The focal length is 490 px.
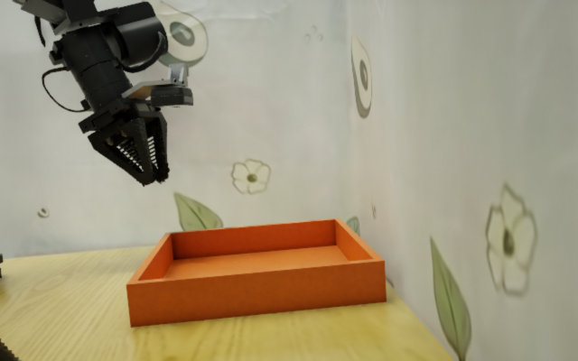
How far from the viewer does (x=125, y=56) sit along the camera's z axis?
639 millimetres

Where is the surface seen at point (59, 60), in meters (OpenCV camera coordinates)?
(-0.284, -0.149, 0.608)

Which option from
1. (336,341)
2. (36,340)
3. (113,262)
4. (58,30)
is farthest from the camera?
(113,262)

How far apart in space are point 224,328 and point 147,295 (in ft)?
0.242

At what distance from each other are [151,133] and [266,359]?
38.3 cm

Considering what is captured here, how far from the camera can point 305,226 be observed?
25.34 inches

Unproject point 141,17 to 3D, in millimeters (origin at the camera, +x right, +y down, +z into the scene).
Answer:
(-193, -213, 642)

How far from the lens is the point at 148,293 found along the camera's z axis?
1.405 ft

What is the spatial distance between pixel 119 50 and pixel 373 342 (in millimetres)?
479

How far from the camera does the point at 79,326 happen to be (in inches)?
17.43

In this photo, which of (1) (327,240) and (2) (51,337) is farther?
(1) (327,240)

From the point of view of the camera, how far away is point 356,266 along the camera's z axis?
442mm

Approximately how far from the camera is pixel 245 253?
64.0 centimetres

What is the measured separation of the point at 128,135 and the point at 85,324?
0.229 metres

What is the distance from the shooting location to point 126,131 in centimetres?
58.0

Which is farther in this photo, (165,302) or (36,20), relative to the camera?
(36,20)

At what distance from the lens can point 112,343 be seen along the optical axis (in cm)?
40.1
